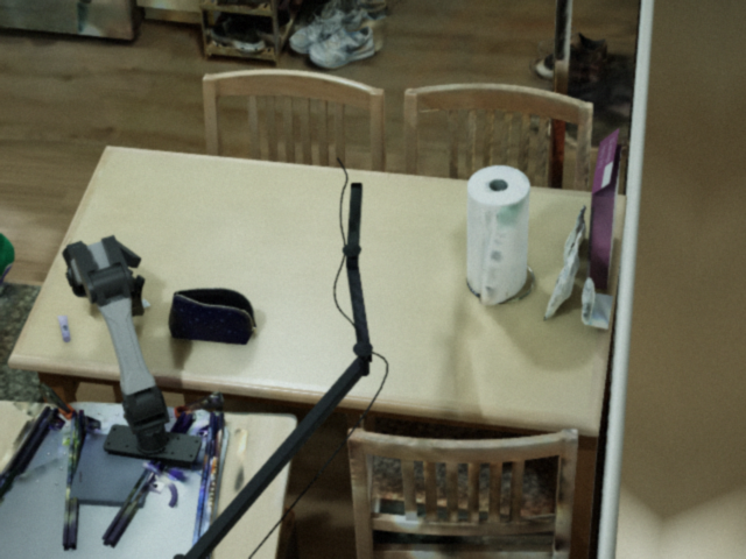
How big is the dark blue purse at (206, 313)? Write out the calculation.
True size ≈ 19.0 cm
Endpoints: (170, 311), (255, 318)
Apparent size = √((255 - 170)² + (318 - 311)²) = 85 px
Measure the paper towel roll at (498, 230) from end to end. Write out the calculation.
True size ≈ 31.6 cm
Endpoints: (498, 165), (498, 302)
Apparent size = 302 - 165 = 137 px
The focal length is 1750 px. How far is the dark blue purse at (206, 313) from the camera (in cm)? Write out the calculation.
Depth = focal length · true size / apparent size = 1750 · 19.0 / 85 = 391.2 cm
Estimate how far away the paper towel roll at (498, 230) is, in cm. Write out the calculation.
Depth = focal length · true size / apparent size = 1750 · 31.6 / 137 = 403.6 cm
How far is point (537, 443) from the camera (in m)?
3.544
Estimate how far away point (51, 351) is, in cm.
392.1
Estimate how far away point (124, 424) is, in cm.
376.2
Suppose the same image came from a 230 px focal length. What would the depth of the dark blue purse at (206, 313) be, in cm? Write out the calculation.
Depth = focal length · true size / apparent size = 230 · 19.0 / 85 = 51.4 cm
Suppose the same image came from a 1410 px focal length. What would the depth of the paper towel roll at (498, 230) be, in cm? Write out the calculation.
Depth = focal length · true size / apparent size = 1410 · 31.6 / 137 = 325.2 cm
